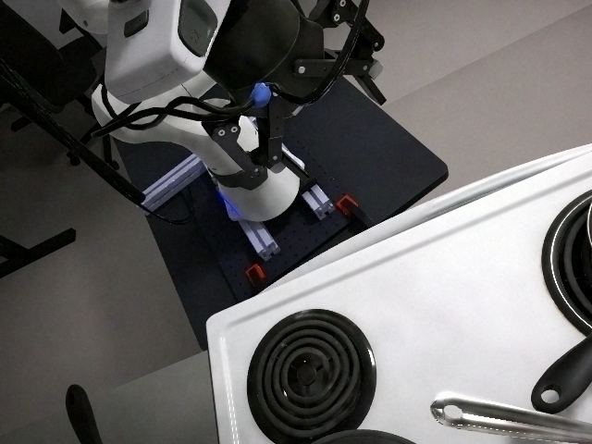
The small black frying pan at (576, 363) lies at roughly 45.7 cm from the camera.
Of the two, the surface at (339, 117) and the surface at (232, 118), the farther is the surface at (339, 117).
The distance from the camera to the surface at (386, 156) is 98.0 cm.
As the crow flies, the surface at (499, 26) to the small black frying pan at (576, 363) is 194.4 cm.
Looking through the camera, the surface at (269, 351) is about 67.6 cm away.
The camera sees the surface at (499, 26) at a depth of 202.6 cm.
From where the picture was taken, the surface at (144, 171) is about 127.7 cm away.
The distance between the lens and the surface at (585, 370) is 45.2 cm.
